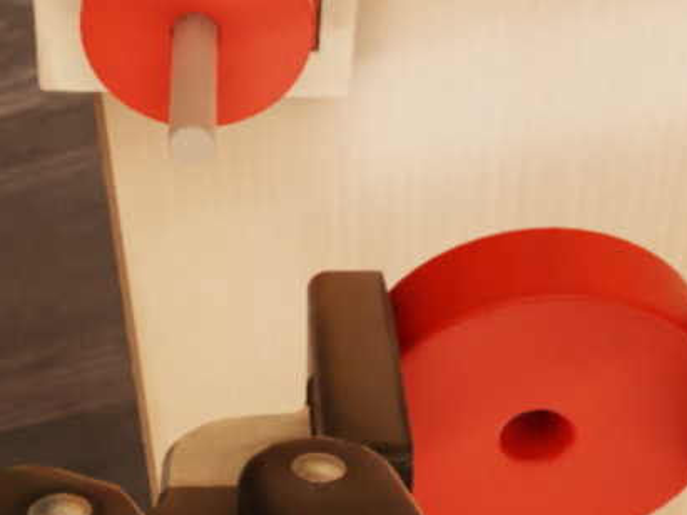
<question>the depth at the red disc seen at (269, 0)?
A) 14.9cm
B) 76.2cm
C) 44.2cm
D) 25.6cm</question>
<answer>D) 25.6cm</answer>
<question>Distance from camera: which is greater, the surface at (554, 132) or the surface at (475, 450)?
A) the surface at (554, 132)
B) the surface at (475, 450)</question>
<answer>A) the surface at (554, 132)</answer>
<question>How far is it from the red disc seen at (269, 0) over to the surface at (371, 2)?
A) 4.2cm
B) 1.2cm
C) 2.3cm
D) 0.7cm</question>
<answer>A) 4.2cm</answer>
<question>Can you tell how far the surface at (510, 254) is from the camera?
A) 15.5cm
B) 22.6cm</question>
<answer>A) 15.5cm</answer>
<question>Which of the surface at (557, 191) or the surface at (300, 34) is the shorter distance from the camera?
A) the surface at (557, 191)
B) the surface at (300, 34)</question>
<answer>B) the surface at (300, 34)</answer>
<question>how far away is the surface at (371, 2) from the camera in this shot
A) 29.5cm
B) 19.1cm</question>
<answer>A) 29.5cm</answer>
<question>Is it more than 20cm from the camera to the surface at (290, 455)?
A) No
B) Yes</question>
<answer>A) No</answer>
